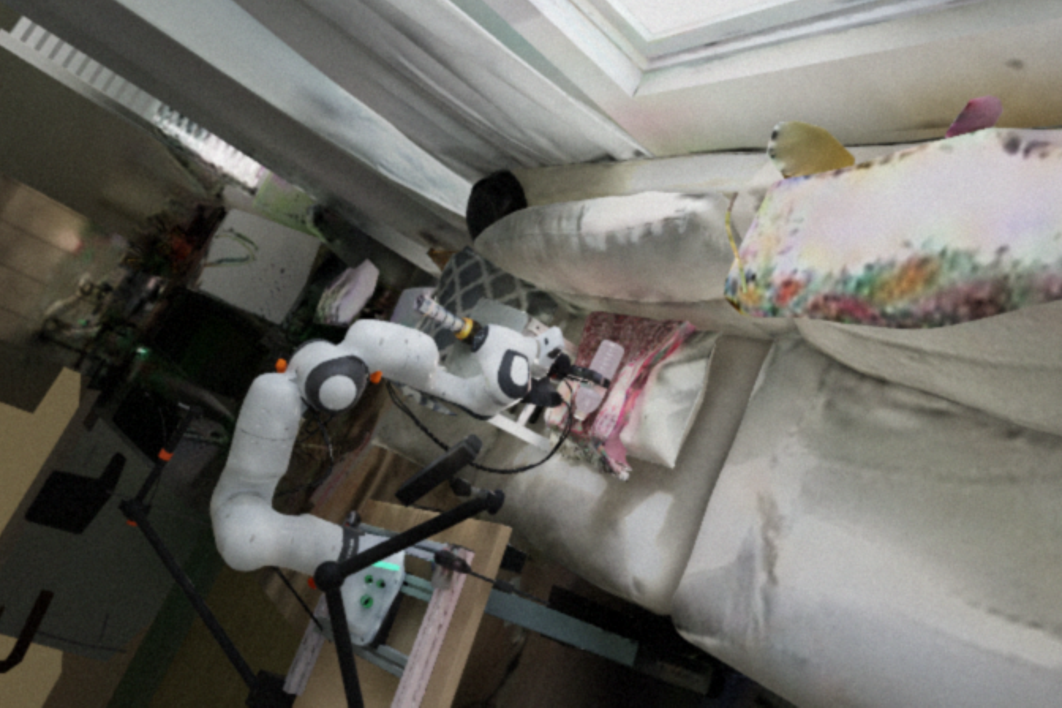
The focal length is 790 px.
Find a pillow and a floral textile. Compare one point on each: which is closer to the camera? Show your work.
Pillow: pixel (683, 383), depth ≈ 172.4 cm
Floral textile: pixel (901, 269), depth ≈ 110.0 cm
Comparison: 110.0 < 172.4
Closer to the camera: floral textile
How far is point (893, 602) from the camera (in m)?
1.273
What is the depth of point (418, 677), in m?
1.485
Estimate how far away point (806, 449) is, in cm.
154.6
